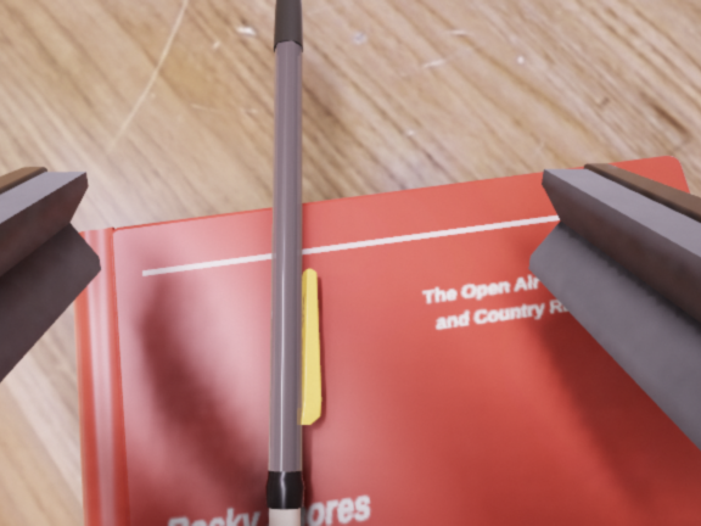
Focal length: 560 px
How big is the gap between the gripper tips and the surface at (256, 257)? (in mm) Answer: 28 mm.
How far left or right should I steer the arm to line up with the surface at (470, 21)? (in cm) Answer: 5.6 cm to the right.
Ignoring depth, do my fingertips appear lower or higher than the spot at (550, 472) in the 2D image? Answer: Higher.
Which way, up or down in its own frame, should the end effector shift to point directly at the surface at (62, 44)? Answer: Up.
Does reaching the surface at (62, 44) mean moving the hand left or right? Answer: Left.
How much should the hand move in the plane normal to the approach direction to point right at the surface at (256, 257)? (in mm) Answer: 14 mm to the left, 19 mm down.
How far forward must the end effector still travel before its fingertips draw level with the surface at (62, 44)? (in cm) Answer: 9.8 cm.
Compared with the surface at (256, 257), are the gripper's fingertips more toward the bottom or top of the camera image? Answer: Top.
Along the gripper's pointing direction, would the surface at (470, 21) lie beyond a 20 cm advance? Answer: No.
